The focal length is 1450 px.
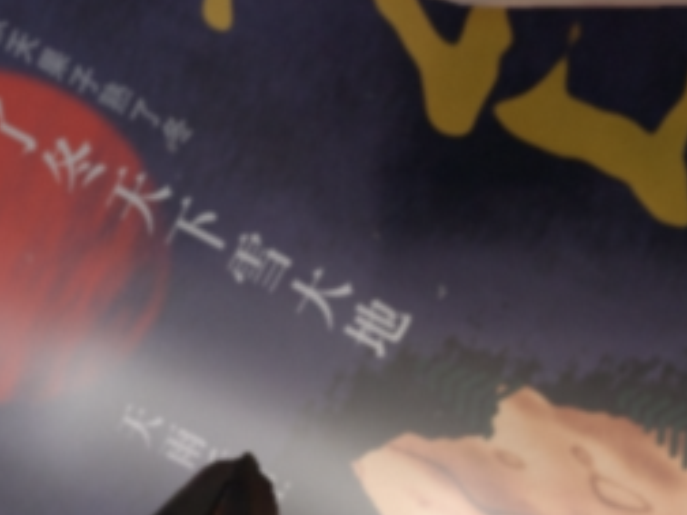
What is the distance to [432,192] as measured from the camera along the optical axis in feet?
0.438

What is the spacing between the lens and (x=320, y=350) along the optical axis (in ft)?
0.458

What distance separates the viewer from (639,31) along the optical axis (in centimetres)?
12.7

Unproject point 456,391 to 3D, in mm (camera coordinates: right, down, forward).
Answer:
(11, 13, 139)

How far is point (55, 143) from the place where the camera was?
0.136 metres

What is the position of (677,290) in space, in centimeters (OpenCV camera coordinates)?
(3.1, 0.3, 13.4)

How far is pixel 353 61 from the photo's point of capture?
0.131m

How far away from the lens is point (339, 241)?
5.35 inches

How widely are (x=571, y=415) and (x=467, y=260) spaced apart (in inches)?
0.74

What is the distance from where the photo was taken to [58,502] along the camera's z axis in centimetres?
14.7

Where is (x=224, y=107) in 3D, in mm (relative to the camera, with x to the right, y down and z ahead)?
(-10, -13, 133)

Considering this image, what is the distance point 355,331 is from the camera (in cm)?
13.9

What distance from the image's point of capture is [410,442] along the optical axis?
142mm

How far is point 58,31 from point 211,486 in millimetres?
49
